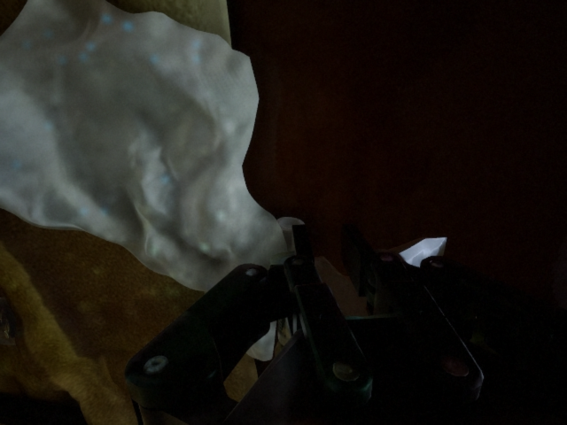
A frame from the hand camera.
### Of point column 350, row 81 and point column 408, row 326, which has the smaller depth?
Point column 408, row 326.

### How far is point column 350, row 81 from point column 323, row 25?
Around 27 mm.

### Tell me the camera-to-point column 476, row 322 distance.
Around 110 mm.

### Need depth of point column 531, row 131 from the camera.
Around 150 mm.

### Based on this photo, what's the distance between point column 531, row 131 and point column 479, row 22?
Around 57 mm.

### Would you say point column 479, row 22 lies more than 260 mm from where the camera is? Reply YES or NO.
NO.

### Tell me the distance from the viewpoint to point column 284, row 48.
Around 149 mm.

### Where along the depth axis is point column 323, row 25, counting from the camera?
Around 143 mm.

